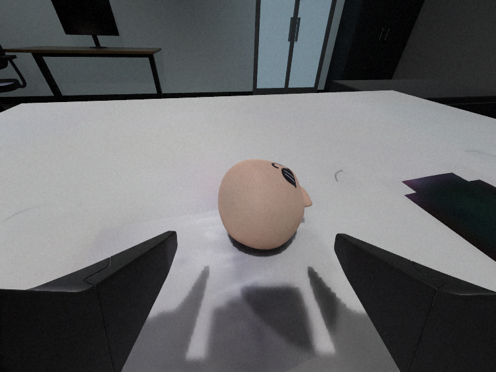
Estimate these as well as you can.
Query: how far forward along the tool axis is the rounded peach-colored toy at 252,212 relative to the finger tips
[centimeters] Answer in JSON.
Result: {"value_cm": 4.3}
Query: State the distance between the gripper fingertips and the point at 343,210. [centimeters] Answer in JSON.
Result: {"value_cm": 17.5}
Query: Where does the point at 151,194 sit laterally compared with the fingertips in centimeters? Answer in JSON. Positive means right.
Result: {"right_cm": -12.8}
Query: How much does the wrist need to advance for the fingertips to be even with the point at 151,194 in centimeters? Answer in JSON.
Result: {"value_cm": 15.1}
